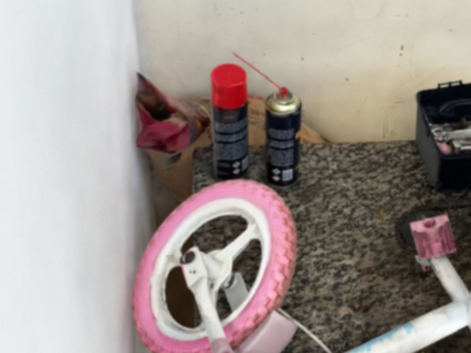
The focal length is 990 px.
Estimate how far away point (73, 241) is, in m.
0.97
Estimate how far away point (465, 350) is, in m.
1.39
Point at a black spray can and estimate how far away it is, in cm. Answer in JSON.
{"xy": [229, 163], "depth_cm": 151.4}
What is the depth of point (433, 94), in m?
1.59
